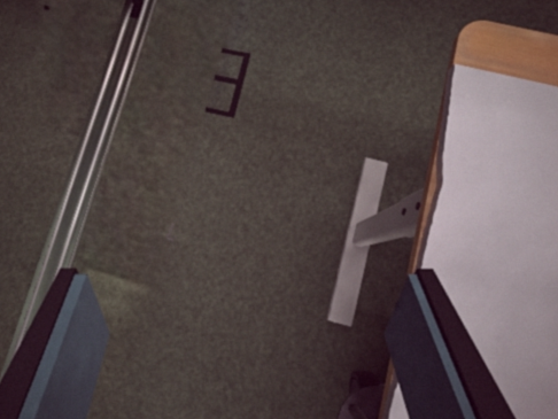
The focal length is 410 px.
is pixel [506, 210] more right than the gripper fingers yep
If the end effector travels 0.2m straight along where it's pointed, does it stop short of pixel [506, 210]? yep
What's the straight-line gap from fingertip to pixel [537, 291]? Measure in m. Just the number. 0.431
